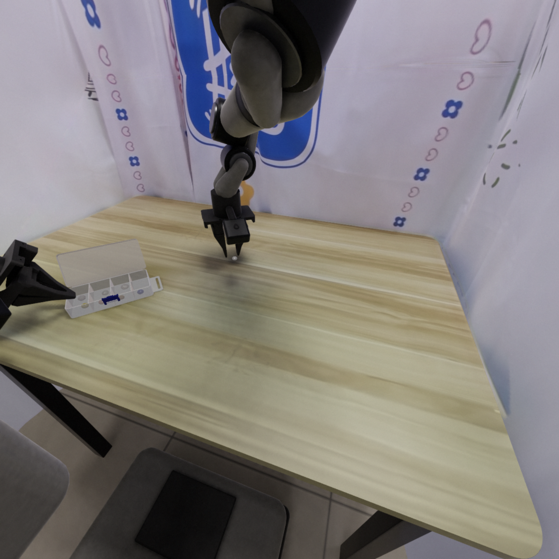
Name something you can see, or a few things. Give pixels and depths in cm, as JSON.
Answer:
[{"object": "plastic compartment box", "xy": [95, 281], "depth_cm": 48.1}]

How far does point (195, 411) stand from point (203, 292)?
231 mm

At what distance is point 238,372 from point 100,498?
89.6 cm

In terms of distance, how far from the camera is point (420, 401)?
330mm

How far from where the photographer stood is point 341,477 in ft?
0.869

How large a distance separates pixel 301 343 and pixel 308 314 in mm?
67

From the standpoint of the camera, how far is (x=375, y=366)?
37.1 cm

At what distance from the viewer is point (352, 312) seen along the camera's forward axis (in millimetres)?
458

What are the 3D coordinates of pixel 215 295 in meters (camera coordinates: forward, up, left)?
(0.488, -0.032, 0.123)

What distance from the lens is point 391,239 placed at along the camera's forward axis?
0.684m

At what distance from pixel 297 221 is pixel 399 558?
1013 millimetres

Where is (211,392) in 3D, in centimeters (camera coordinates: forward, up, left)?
(33.5, -15.0, 9.1)

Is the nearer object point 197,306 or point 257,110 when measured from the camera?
point 257,110

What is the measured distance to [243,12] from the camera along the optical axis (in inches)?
6.00

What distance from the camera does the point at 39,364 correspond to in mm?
364

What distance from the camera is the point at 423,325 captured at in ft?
1.435

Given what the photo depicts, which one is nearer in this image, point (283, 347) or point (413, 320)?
point (283, 347)

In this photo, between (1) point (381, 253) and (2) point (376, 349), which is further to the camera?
(1) point (381, 253)
